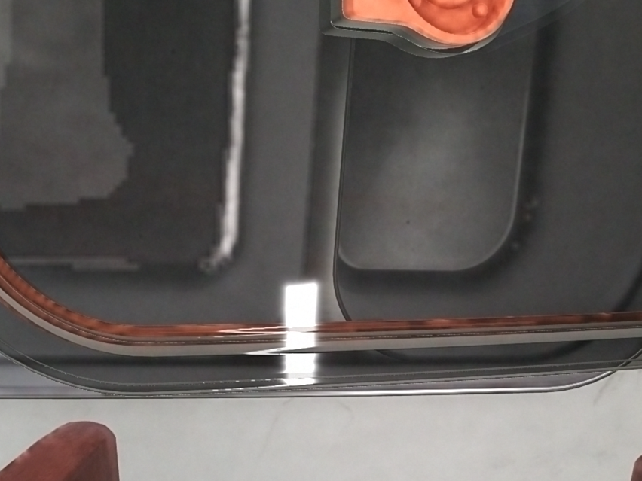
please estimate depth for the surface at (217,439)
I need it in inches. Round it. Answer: about 10 inches
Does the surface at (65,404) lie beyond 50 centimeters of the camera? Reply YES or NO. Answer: NO
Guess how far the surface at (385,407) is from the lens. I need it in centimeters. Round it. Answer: about 26 centimeters
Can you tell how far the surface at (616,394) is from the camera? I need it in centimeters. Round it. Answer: about 28 centimeters
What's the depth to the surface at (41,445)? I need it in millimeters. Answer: about 109 millimeters
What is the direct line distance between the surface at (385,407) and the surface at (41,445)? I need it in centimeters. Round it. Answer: about 16 centimeters
